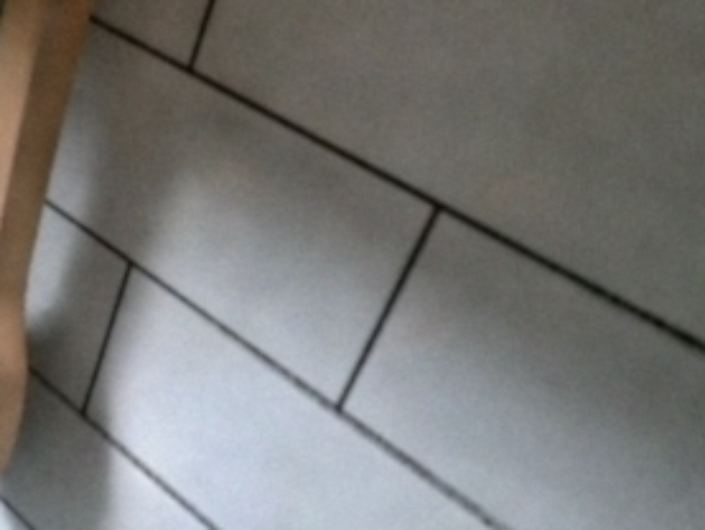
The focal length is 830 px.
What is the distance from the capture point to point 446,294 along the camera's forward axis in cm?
12.4

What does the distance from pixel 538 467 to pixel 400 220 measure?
40mm

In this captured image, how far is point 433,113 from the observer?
0.121 meters

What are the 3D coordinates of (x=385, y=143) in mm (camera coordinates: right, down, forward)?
(4, -17, 125)

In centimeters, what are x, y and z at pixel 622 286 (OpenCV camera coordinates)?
(3.3, 0.3, 11.3)

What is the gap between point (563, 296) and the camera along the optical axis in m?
0.117

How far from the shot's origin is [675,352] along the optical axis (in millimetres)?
111

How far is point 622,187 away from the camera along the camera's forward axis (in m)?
0.112

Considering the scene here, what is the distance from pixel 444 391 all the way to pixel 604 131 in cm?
4.1

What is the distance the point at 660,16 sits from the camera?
0.107 metres

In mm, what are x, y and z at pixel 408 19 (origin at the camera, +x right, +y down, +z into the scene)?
(7, -33, 121)

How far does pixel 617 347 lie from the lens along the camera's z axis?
0.115 metres

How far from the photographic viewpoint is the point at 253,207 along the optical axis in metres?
0.138

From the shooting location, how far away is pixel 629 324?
11.3 centimetres
